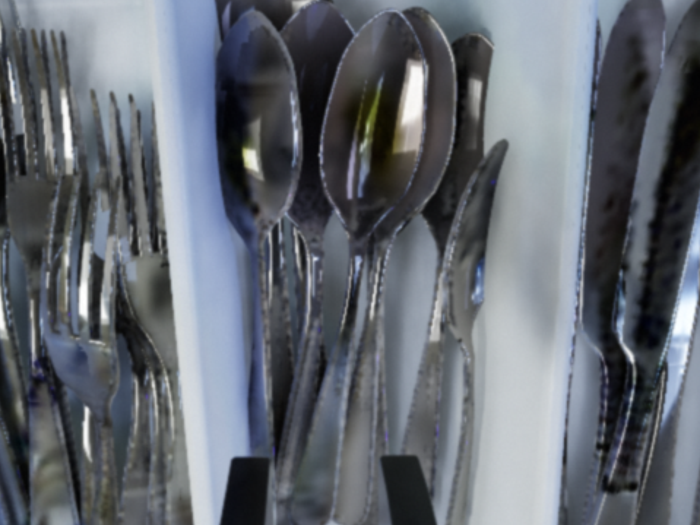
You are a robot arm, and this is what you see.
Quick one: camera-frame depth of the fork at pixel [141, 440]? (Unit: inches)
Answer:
Approximately 8.3 in
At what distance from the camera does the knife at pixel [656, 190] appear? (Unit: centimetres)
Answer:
Approximately 20.7 cm
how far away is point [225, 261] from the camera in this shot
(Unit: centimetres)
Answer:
Approximately 18.8 cm
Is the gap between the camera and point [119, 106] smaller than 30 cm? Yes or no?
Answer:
Yes
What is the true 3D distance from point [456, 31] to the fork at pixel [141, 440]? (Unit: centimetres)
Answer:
Approximately 15.6 cm
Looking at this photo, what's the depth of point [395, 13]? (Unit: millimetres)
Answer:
Approximately 175 mm
